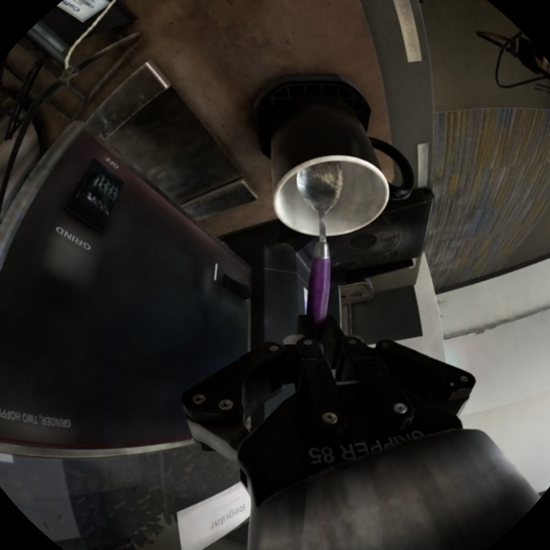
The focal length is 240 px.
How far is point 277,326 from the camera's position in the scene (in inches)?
12.30

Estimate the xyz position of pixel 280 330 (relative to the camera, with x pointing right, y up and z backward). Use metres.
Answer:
(0.007, -0.074, -0.311)

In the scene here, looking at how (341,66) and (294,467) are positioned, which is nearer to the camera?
(294,467)

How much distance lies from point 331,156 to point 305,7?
0.458ft

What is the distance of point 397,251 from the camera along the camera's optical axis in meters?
0.427

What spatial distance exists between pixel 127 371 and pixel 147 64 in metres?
0.225

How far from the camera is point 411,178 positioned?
163mm

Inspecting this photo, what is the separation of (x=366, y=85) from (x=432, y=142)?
0.116 metres

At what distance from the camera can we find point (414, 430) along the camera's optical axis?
6.0 centimetres

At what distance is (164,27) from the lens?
103 millimetres

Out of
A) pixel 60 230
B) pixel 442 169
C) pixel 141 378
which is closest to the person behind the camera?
pixel 60 230

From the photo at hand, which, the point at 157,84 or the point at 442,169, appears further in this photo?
the point at 442,169

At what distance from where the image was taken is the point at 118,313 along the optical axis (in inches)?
3.82

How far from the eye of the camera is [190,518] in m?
0.084

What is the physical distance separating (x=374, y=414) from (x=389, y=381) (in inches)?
0.62

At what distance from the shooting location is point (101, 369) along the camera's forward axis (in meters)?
0.081

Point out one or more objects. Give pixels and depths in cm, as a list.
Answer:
- spoon (320, 190): 16.9 cm
- black drip tray (355, 96): 15.9 cm
- black rack (106, 77): 12.4 cm
- mug (323, 138): 12.7 cm

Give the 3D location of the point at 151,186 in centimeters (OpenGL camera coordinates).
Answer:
(-7.8, 5.6, -13.0)
